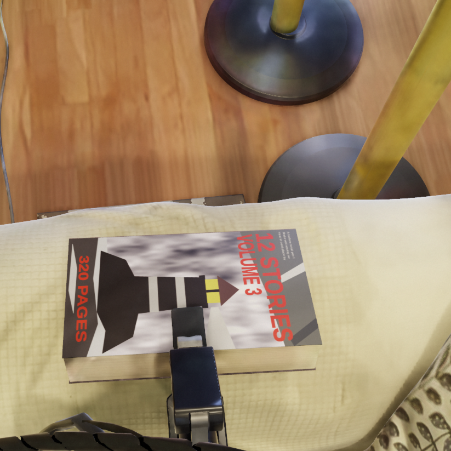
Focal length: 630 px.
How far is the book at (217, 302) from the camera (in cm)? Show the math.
Real size ≈ 17.1 cm
Edge pixels: (64, 311), (311, 298)
Size in pixels = √((311 − 64)² + (311 − 298)²) = 247 px
Depth = focal length × real size ÷ size in pixels = 630 × 17.1 ÷ 247 = 43.6 cm
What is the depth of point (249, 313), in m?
0.429
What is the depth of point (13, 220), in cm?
125.5
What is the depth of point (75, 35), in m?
1.413
